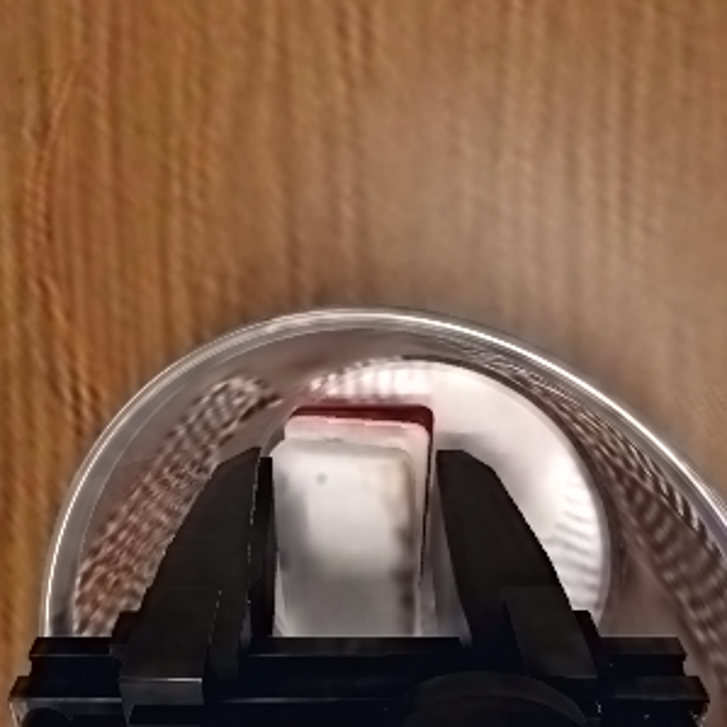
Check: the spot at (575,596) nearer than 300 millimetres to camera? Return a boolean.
true
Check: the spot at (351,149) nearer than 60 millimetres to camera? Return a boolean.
false
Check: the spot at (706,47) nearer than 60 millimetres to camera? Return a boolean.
false
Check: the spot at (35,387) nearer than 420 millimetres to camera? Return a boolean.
true
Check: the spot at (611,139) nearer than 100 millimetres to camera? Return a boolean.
false
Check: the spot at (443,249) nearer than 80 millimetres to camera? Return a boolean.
false
